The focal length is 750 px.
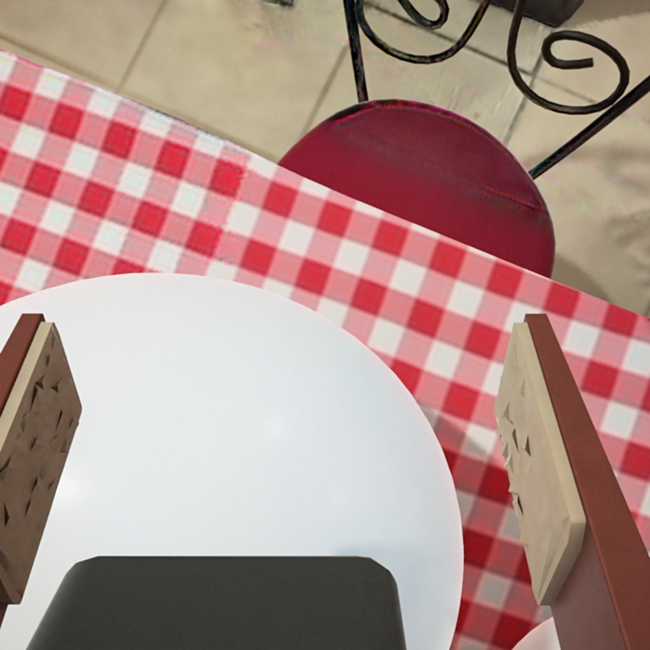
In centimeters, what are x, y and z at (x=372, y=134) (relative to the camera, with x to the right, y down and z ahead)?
(4.4, -17.6, 69.0)

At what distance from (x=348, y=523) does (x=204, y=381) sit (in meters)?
0.061

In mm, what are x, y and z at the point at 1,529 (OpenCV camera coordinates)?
(-45, 28, 103)

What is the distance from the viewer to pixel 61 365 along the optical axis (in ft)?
0.413

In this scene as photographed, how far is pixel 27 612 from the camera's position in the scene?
19.9 cm

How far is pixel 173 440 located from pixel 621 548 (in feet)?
0.478

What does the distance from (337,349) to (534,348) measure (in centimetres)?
15.0

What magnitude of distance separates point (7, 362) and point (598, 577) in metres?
0.089

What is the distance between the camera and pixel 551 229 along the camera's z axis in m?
0.689

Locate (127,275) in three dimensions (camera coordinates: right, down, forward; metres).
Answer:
(-0.075, -0.019, 0.284)

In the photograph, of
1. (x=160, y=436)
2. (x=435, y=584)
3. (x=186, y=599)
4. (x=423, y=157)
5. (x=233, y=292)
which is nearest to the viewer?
(x=186, y=599)

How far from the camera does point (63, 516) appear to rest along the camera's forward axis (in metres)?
0.203

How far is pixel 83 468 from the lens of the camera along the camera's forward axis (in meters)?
0.208

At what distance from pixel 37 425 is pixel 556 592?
0.267 ft

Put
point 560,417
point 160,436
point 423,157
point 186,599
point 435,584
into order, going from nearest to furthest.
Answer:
point 186,599, point 560,417, point 160,436, point 435,584, point 423,157

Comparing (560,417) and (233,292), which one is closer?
(560,417)

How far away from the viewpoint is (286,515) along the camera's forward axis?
213 millimetres

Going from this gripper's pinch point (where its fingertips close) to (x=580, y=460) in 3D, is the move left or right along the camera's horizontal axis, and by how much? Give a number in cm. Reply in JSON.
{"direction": "right", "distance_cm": 4.1}

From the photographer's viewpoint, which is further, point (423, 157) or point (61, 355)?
point (423, 157)

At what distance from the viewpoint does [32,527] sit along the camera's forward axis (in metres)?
0.114

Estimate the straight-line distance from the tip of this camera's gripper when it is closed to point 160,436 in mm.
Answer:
95

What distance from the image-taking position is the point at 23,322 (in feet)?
0.400

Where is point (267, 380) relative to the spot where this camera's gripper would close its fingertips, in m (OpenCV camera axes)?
(-0.011, 0.010, 0.103)

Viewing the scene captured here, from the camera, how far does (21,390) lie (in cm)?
11.2

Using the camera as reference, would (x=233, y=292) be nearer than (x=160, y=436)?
No

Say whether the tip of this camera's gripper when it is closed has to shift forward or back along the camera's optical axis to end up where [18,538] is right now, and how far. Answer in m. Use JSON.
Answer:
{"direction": "back", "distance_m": 0.023}

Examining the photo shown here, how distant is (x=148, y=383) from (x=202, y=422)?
0.021 m
